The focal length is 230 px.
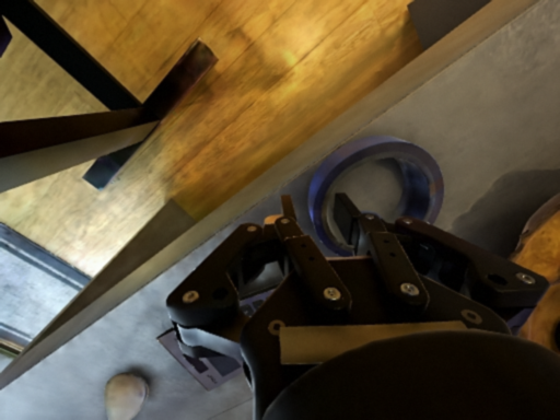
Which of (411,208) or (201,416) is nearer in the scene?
(411,208)

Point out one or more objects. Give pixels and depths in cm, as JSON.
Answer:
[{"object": "wooden spoon", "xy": [119, 397], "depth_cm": 29.0}, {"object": "blue tape roll", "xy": [368, 149], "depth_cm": 14.7}]

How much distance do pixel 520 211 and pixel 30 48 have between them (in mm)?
1255

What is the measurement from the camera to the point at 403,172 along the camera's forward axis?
0.180 m

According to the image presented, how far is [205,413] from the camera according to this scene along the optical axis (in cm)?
32.8

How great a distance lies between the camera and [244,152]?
35.95 inches

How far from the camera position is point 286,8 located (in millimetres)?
723

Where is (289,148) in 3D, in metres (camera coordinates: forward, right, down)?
(0.914, 0.037, -0.246)

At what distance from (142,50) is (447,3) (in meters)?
0.905

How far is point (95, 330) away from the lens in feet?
0.796

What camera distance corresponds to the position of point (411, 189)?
0.180 meters

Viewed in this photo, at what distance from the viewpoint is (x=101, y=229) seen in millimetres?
1031

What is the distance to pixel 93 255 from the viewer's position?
1090 mm

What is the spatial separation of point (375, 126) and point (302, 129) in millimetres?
763

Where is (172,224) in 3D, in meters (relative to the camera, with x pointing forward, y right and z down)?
(0.886, -0.415, 0.057)

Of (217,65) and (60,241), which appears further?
(60,241)

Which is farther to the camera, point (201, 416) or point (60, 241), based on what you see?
point (60, 241)

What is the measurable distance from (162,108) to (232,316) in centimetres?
81.6
